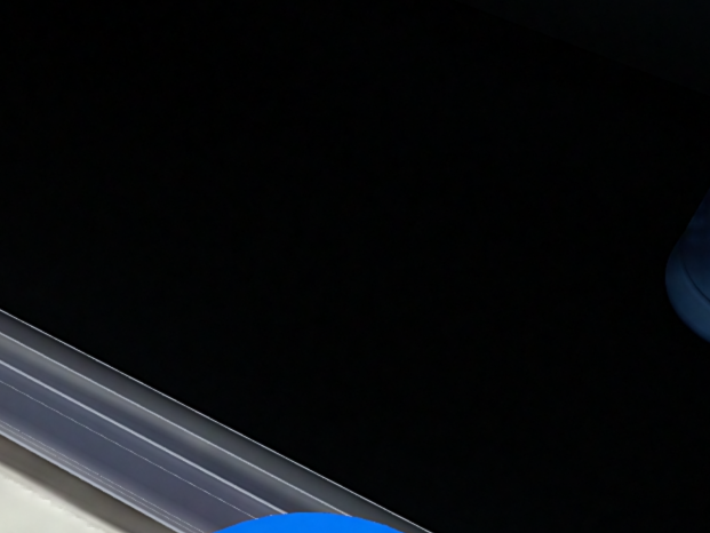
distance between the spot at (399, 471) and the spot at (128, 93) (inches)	12
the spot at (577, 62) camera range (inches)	25
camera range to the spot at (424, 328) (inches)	20
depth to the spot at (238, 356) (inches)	19
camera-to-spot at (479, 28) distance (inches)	25
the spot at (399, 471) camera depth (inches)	18
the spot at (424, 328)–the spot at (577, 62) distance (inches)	9
